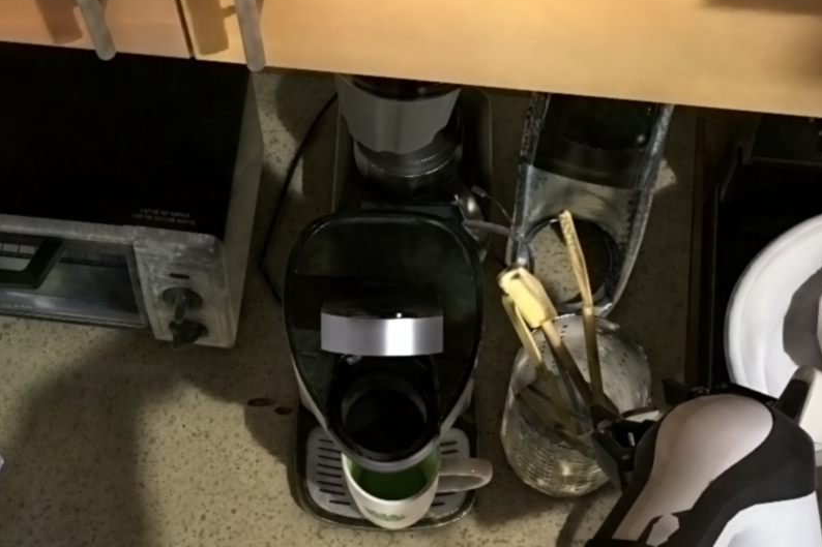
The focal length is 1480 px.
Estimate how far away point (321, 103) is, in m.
1.593
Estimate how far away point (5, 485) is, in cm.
146.0
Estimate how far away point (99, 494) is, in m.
1.446
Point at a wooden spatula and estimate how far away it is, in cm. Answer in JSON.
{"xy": [535, 310], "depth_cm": 124.7}
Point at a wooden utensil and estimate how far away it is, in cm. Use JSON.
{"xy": [546, 413], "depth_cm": 131.5}
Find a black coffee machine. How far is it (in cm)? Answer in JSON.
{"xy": [361, 377], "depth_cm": 120.5}
